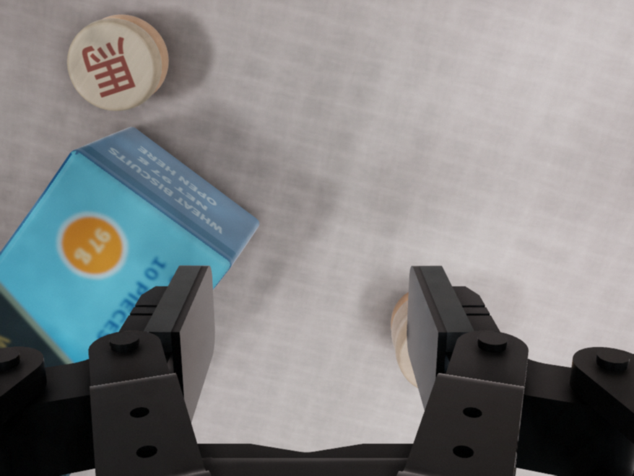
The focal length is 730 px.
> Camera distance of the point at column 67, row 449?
0.120m
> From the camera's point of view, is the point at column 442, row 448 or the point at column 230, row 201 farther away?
the point at column 230, row 201
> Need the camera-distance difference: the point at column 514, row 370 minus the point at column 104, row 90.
-0.087m
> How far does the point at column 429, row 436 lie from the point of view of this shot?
0.090m
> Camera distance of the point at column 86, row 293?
0.195m
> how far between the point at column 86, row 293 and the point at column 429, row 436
0.129m
